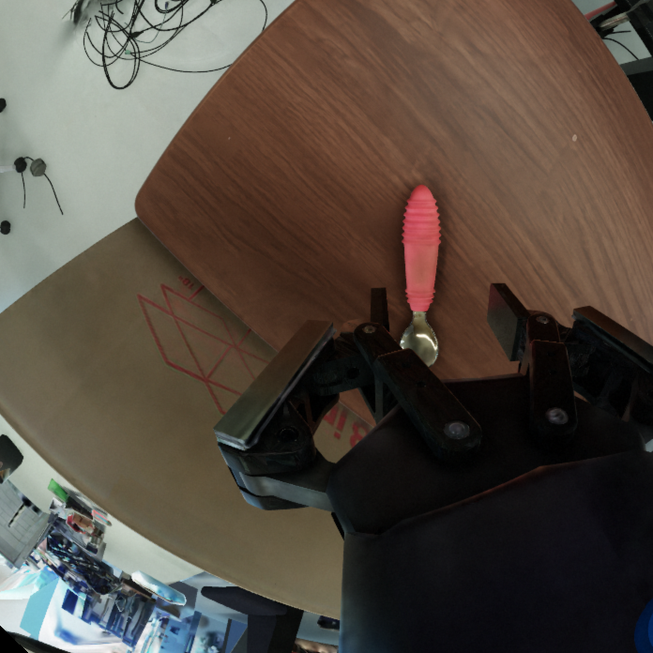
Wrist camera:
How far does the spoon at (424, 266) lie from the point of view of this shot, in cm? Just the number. 20.5
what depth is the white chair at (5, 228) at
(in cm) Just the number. 112.5
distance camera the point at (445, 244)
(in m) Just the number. 0.210
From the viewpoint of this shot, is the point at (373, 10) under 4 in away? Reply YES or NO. NO
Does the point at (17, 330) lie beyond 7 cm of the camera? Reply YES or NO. YES
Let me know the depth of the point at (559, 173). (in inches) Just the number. 6.8
